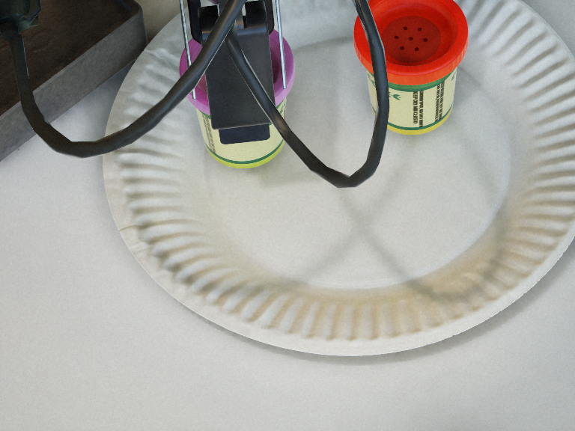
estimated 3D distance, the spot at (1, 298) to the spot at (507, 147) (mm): 241
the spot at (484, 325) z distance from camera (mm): 1004
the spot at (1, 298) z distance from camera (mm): 1025
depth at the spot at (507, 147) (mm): 1053
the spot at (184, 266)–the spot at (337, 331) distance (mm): 76
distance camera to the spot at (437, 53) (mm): 1024
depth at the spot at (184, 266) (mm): 1010
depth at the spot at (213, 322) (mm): 1012
